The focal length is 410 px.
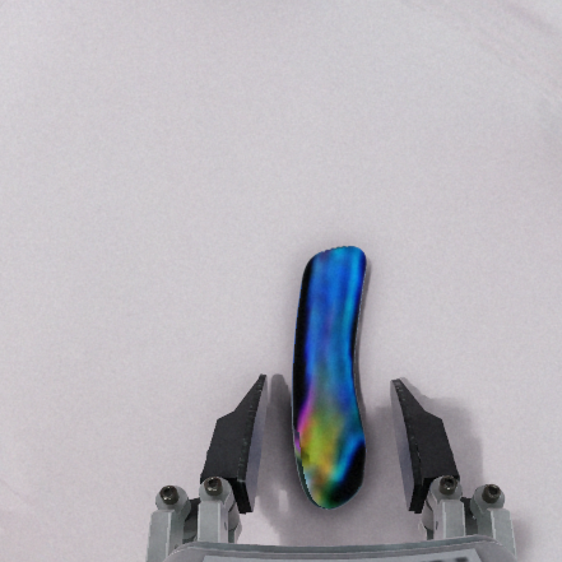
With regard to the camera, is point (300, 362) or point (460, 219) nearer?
point (300, 362)

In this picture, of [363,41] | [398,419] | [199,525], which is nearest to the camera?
[199,525]

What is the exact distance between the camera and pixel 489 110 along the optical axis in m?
0.198

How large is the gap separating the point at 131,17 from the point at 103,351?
0.210 m

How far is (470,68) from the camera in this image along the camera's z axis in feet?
0.671

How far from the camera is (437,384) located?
17.6cm

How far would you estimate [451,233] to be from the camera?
0.616ft

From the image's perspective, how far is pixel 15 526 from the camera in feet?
0.531

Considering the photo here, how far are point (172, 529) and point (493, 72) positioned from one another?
27.1 cm

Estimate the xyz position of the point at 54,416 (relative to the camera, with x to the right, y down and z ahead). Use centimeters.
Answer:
(-11.5, 6.3, 17.7)

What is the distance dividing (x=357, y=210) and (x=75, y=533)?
0.215 meters

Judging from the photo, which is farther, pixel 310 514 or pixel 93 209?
pixel 93 209

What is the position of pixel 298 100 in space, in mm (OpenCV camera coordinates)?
(8, -97, 205)

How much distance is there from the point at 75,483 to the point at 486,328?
217mm

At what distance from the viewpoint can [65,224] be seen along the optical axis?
19.7cm

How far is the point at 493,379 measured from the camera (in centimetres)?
17.5

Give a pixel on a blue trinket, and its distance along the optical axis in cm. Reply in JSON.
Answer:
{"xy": [333, 335], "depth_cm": 16.8}

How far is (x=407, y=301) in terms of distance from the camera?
0.184m
